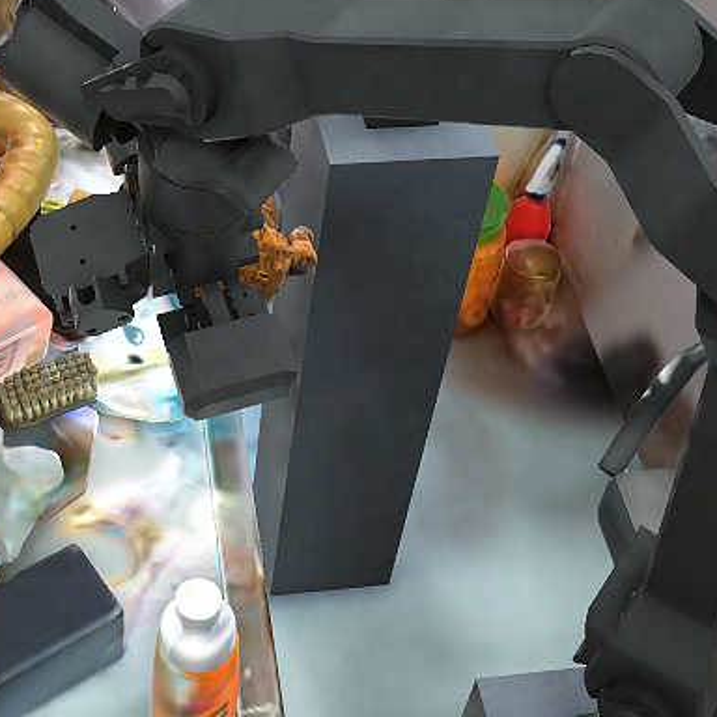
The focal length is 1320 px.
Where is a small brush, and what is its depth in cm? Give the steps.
Pixel: (83, 385)
Opposite edges: (0, 406), (98, 373)
Size in pixels = sqrt((98 - 0)^2 + (406 - 373)^2) = 103 px
True size: about 6.4 cm
Depth = focal length * true size / size in pixels = 1320 * 6.4 / 103 = 82.0 cm
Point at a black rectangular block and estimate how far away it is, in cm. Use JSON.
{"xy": [10, 643], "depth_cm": 69.3}
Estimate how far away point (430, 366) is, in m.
1.254
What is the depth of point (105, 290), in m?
0.661
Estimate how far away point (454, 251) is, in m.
1.142
